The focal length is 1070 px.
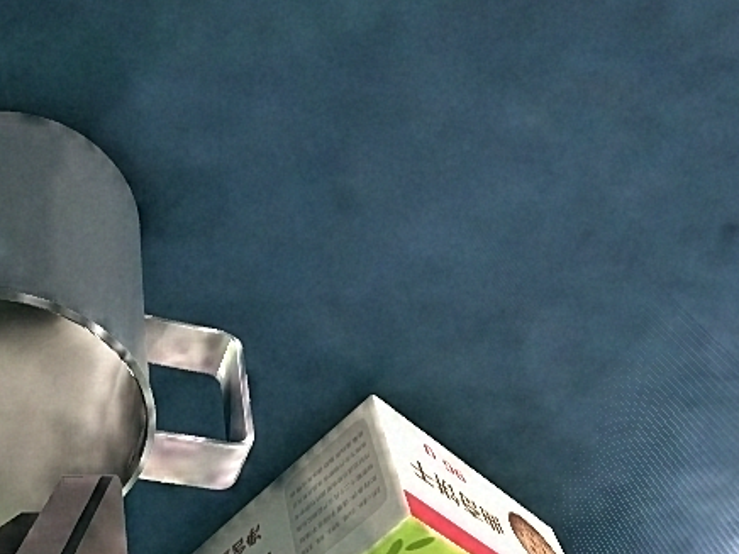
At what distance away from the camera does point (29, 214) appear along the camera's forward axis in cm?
21.7

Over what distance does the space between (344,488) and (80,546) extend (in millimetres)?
193

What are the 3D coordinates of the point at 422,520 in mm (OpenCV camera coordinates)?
(14, 66, 284)

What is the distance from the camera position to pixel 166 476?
22.1cm

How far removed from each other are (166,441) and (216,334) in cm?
4.5

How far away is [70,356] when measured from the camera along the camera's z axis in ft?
0.896

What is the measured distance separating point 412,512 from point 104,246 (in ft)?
0.367

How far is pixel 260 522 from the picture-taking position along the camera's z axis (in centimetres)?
32.8

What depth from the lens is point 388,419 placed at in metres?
0.320

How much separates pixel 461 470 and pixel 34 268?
0.179 m

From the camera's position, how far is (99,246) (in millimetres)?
224

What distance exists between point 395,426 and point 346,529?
38mm

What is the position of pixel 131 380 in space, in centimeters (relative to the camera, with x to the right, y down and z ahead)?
(-5.4, 2.4, 24.0)

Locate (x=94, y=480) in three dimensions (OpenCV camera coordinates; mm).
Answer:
(-35, 26, 135)

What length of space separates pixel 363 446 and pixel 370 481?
1.5 centimetres

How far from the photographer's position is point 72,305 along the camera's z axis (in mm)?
197

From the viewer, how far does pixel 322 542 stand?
0.985 ft

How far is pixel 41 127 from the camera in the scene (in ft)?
0.833
